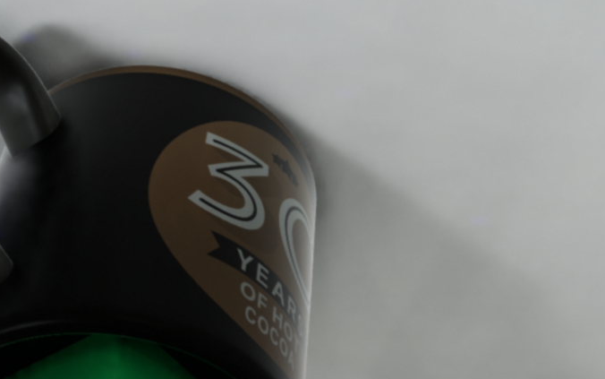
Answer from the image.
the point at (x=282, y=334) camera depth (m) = 0.24
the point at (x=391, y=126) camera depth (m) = 0.29
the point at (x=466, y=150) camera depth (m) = 0.30
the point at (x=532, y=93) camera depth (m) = 0.28
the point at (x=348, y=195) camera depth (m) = 0.31
